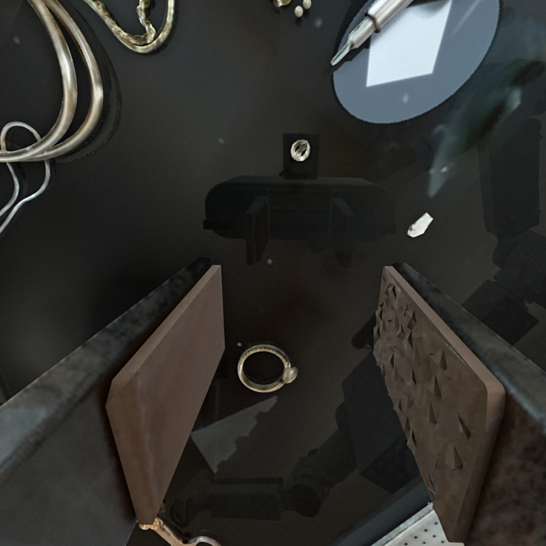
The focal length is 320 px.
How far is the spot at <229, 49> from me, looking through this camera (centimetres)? 10.3 cm
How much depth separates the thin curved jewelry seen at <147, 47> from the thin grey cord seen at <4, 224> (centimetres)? 2.4 cm
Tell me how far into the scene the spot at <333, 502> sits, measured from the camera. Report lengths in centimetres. 16.2 cm
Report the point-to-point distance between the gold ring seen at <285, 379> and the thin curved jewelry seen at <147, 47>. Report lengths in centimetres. 12.5 cm
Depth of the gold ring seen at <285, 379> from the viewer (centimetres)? 13.2 cm
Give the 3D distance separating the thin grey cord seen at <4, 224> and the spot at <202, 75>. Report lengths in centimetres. 9.2 cm
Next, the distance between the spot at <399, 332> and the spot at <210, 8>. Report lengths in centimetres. 10.9 cm
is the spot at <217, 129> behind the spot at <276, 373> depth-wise no
